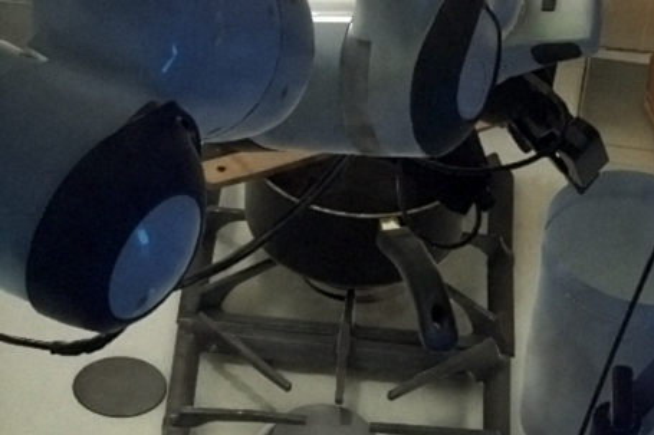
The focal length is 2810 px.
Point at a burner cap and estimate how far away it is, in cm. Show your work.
Location: (101, 388)
Endpoints: (71, 386), (166, 386)
Apparent span = 166 - 71 = 95 px
True span ~ 7.1 cm
Distance from the camera = focal length * true span / apparent span = 2810 * 7.1 / 95 = 210.0 cm
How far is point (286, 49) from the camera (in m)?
1.485
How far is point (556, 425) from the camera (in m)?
2.077
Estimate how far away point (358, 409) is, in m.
2.171
